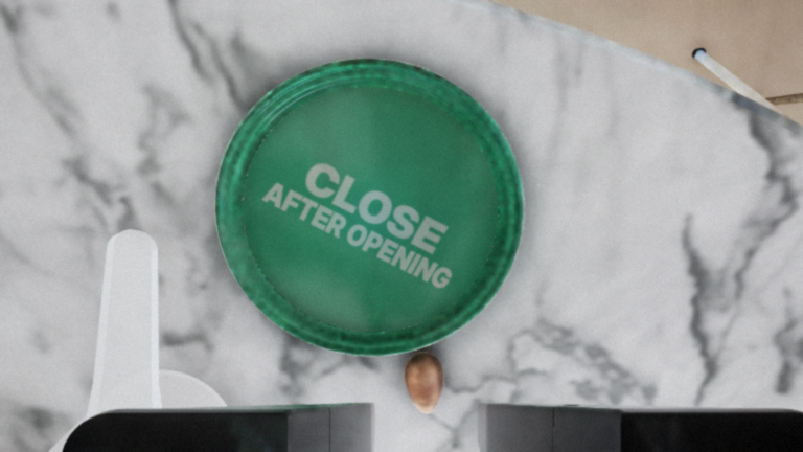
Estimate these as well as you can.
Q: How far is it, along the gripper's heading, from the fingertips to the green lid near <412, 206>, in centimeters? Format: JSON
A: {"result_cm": 0.7}
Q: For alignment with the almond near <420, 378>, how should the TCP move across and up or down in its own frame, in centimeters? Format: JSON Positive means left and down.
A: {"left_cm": 0.1, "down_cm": -0.4}
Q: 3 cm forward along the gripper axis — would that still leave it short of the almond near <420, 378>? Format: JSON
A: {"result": false}
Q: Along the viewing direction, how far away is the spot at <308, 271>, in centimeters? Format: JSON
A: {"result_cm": 14.4}
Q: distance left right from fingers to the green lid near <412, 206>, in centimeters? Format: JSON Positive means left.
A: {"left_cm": 0.4}
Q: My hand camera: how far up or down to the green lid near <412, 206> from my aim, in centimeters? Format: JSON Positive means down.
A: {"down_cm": -5.7}
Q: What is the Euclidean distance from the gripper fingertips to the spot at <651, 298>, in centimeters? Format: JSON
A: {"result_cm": 7.9}
